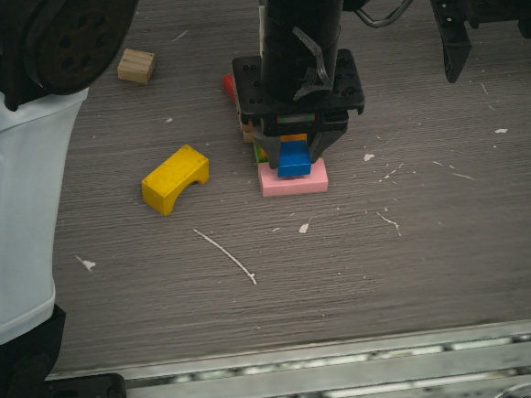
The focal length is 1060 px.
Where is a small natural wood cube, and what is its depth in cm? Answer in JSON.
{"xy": [138, 70], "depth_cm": 102.9}
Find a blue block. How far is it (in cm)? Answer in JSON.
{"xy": [297, 156], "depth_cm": 93.5}
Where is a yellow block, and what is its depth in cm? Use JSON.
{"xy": [157, 194], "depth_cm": 92.2}
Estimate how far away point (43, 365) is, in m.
0.714
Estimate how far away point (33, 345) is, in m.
0.700
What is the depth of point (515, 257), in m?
0.935
